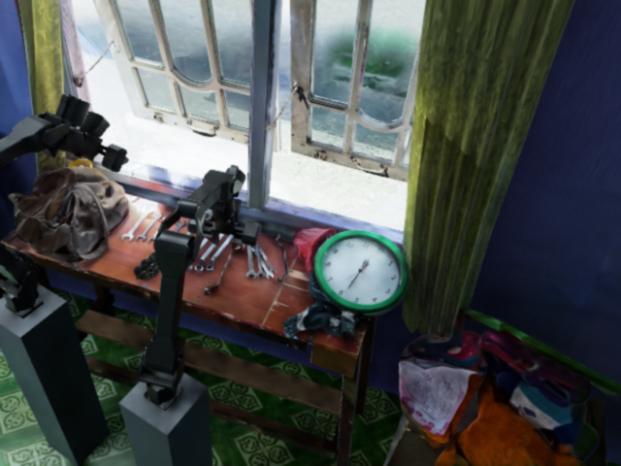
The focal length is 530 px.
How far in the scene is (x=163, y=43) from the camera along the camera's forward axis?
61.72 inches

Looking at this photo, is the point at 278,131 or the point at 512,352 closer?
the point at 512,352

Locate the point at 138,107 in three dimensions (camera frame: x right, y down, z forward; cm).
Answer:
(-60.5, -44.1, 184.6)

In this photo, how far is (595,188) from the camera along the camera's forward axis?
51.90 inches

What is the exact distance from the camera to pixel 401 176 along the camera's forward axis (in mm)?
1723

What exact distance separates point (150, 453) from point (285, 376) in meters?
0.655

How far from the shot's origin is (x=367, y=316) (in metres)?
1.423

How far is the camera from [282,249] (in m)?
1.580

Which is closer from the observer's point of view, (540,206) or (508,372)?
(540,206)

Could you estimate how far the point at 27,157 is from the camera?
1.849 m

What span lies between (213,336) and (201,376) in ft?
0.635

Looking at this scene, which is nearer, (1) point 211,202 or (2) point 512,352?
(1) point 211,202

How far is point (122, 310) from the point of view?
7.440 feet

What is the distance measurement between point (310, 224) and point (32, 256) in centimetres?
80.1

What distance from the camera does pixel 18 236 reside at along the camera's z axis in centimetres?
147.0

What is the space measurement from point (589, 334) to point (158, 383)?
1281 millimetres

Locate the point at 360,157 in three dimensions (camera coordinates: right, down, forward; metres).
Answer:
(0.163, -0.245, 1.715)
